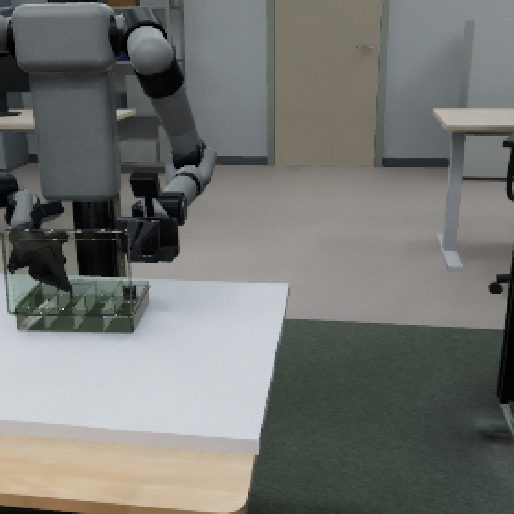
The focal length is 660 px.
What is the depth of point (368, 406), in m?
2.11
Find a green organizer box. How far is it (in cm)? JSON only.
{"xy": [65, 276], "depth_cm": 101.5}
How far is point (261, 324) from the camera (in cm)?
107.6
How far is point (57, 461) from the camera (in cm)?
77.7
